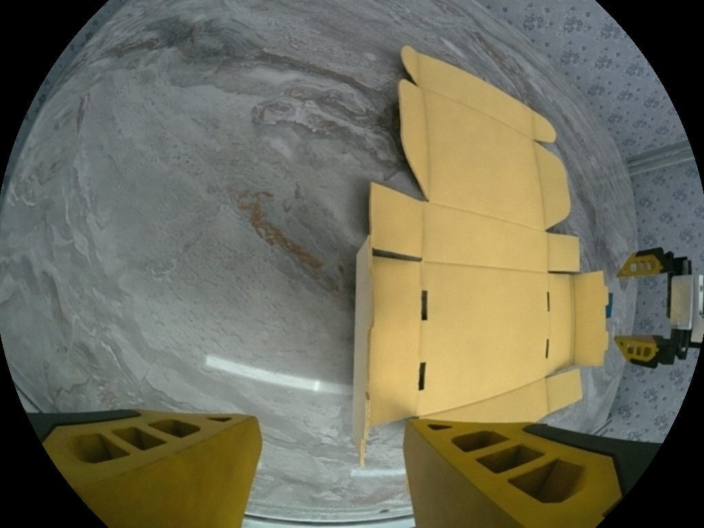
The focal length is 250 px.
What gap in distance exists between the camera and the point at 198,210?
0.400ft

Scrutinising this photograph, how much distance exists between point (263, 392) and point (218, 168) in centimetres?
13.6

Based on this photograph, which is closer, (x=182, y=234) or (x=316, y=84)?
(x=182, y=234)

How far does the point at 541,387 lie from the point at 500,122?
252mm

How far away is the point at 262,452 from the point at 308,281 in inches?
4.77

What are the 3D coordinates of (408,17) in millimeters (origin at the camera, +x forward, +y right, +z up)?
(167, 61, 267)

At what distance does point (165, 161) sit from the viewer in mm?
116

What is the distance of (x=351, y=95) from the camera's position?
5.77 inches

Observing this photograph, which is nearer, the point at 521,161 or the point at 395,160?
the point at 395,160

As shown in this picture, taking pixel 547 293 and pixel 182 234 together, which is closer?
pixel 182 234

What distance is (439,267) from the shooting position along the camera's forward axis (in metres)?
0.153

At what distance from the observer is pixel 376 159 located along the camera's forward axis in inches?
5.84

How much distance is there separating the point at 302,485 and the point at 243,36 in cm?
35.3

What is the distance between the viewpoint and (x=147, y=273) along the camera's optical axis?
0.112m

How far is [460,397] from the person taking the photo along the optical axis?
0.142m

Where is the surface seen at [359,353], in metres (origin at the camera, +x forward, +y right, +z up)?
(0.102, 0.003, -0.038)

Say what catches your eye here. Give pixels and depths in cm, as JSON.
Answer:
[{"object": "yellow unfolded box", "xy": [488, 159], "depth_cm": 17.0}]

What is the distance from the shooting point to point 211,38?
121mm
